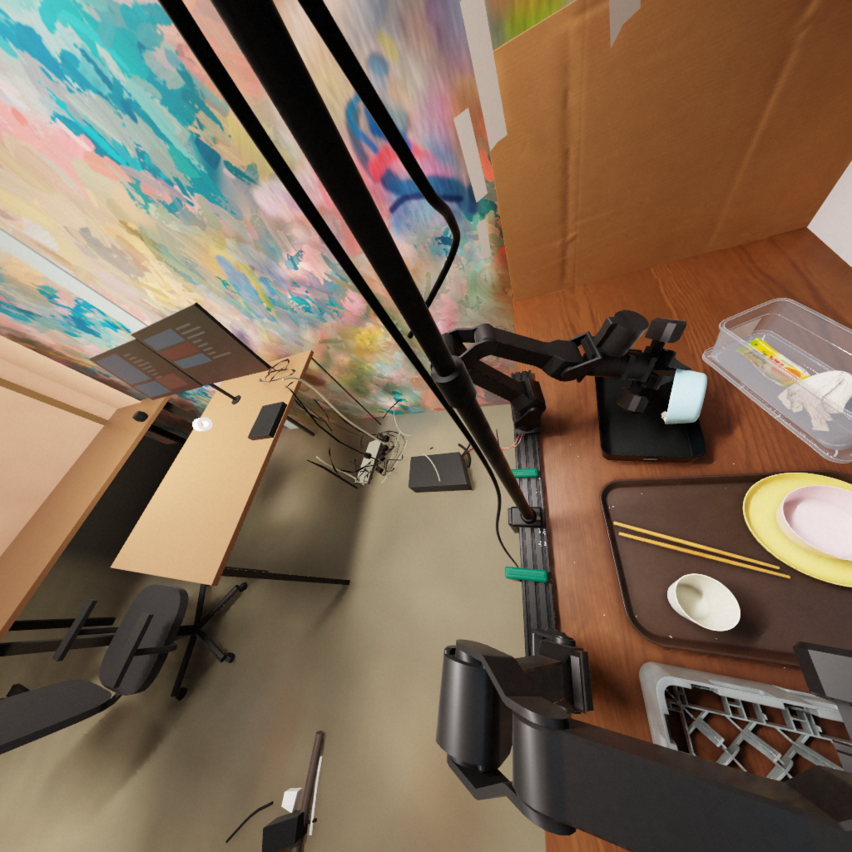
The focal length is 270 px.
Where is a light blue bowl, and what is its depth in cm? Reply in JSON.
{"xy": [684, 399], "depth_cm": 53.1}
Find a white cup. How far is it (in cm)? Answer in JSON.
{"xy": [716, 607], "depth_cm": 46.0}
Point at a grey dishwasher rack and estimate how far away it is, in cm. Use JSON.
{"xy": [659, 728], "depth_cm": 40.2}
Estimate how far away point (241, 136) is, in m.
0.796
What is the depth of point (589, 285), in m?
0.964
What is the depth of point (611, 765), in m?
0.163
